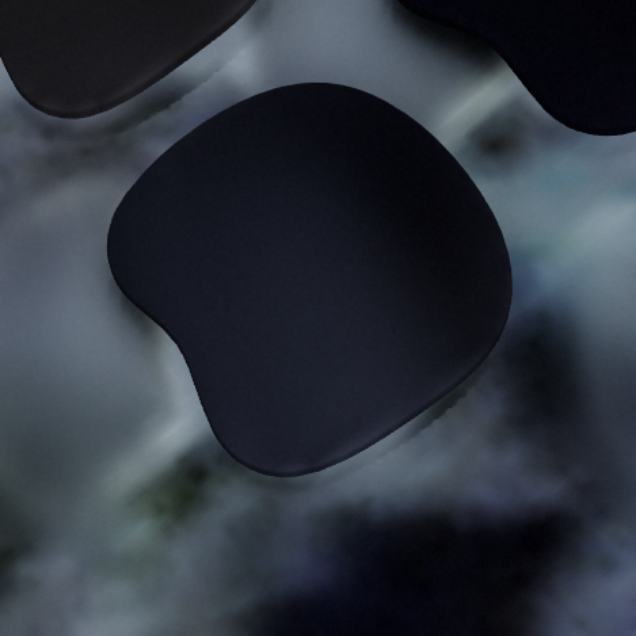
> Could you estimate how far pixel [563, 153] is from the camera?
25.9 centimetres
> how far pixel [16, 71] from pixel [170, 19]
3.1 centimetres
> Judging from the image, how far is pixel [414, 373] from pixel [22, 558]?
7.4 centimetres
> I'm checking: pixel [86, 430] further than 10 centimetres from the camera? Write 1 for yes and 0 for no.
1
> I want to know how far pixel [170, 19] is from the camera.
25.7 centimetres
